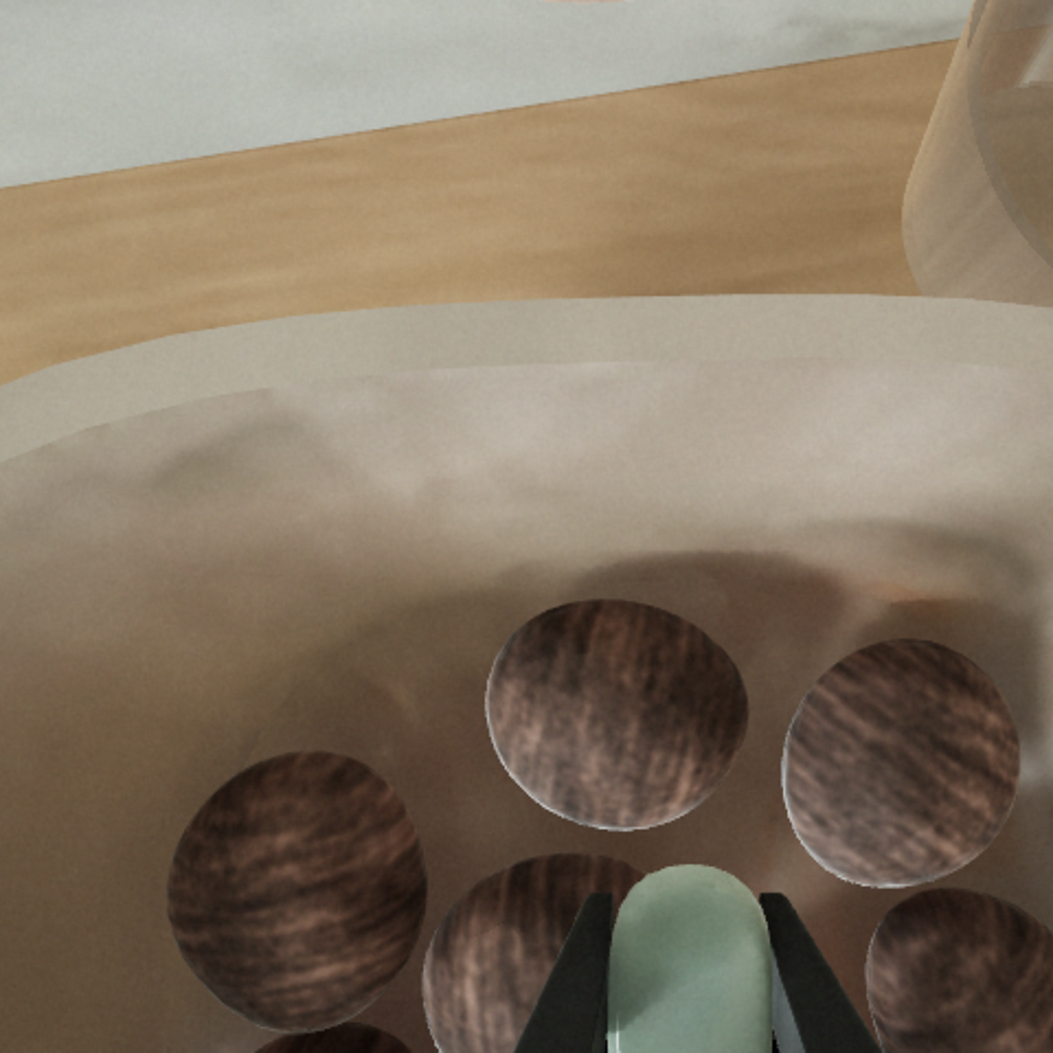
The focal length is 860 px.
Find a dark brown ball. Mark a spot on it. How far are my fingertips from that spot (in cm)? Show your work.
Where the fingertips would meet: pixel (685, 924), depth: about 11.2 cm
Dark brown ball: pixel (284, 907), depth: about 13.8 cm
Ahead = object depth - fingertip depth = 13.8 - 11.2 = 2.6 cm
Right of the fingertips: about -6.3 cm
Down from the fingertips: about 0.9 cm
Distance = sqrt(ahead^2 + right^2 + down^2) = sqrt(2.6^2 + (-6.3)^2 + 0.9^2) = 6.9 cm
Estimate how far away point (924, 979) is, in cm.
15.0
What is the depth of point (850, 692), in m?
0.15
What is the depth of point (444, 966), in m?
0.15
